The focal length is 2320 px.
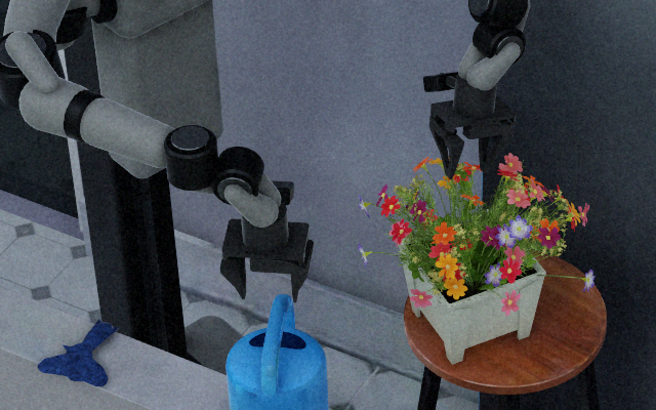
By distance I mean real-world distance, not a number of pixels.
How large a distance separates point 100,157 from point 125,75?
0.994ft

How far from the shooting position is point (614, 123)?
11.188 ft

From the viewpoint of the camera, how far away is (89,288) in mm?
4538

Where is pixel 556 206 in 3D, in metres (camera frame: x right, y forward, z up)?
(0.352, 3.575, -0.002)

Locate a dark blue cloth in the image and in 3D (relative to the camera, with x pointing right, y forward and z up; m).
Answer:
[83,363], at (-0.339, 3.210, -0.219)

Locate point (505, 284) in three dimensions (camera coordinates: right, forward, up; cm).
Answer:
(25.2, 328.5, -11.3)

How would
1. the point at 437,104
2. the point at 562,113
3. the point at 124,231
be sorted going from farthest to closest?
the point at 124,231 → the point at 562,113 → the point at 437,104

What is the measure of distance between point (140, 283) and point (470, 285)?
26.48 inches

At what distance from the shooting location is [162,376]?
10.483 feet

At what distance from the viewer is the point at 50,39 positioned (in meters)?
2.94

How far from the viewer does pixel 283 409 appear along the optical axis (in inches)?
118.03

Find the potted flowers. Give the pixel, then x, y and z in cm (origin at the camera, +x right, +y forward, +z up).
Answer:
(477,300), at (21.1, 327.2, -13.5)

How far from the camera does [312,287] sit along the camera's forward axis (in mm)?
4312

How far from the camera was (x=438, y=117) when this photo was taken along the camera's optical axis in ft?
10.35

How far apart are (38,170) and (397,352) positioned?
0.87m

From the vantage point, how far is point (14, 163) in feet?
15.39

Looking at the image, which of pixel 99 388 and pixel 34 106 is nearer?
pixel 34 106

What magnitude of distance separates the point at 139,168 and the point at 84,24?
0.968ft

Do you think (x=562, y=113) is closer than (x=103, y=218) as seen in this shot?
Yes
